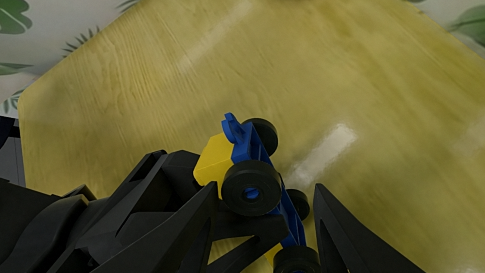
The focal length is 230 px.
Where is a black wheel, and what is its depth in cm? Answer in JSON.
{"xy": [233, 196], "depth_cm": 10.3}
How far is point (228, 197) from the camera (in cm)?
10.2
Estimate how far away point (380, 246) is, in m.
0.061
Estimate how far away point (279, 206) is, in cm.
12.9
